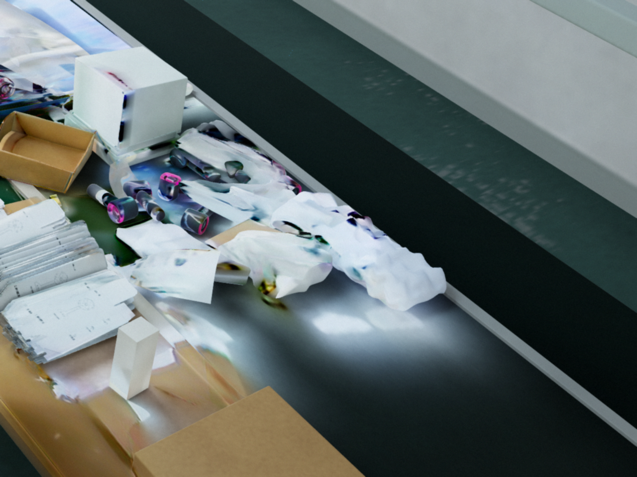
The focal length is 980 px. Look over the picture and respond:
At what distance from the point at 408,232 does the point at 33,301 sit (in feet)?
3.611

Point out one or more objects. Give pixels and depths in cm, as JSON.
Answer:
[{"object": "white box", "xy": [131, 345], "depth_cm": 190.4}, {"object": "handheld appliance", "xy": [129, 206], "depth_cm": 245.3}, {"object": "empty brown cardboard tray", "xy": [53, 163], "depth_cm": 260.2}]

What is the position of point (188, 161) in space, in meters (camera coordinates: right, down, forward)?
(-0.361, -0.215, 2.719)

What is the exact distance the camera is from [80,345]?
2.011m

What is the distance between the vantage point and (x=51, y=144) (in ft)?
8.775

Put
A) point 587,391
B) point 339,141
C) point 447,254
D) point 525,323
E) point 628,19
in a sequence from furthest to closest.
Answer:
point 339,141
point 447,254
point 525,323
point 587,391
point 628,19

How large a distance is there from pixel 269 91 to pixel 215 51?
0.289 metres

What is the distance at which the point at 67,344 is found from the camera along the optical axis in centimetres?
200.1

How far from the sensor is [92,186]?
252.1cm

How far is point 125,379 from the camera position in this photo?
77.09 inches

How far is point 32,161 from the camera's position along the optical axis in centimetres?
246.6

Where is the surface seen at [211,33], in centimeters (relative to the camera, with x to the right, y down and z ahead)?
(-38.2, -73.4, 349.2)

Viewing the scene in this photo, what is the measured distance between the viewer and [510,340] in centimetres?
243.0

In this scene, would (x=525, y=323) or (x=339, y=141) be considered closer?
(x=525, y=323)

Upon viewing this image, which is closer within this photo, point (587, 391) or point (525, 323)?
point (587, 391)

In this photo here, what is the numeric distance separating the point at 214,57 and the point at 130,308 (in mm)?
1383

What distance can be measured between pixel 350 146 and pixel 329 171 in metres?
0.184

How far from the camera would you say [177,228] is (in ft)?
7.876
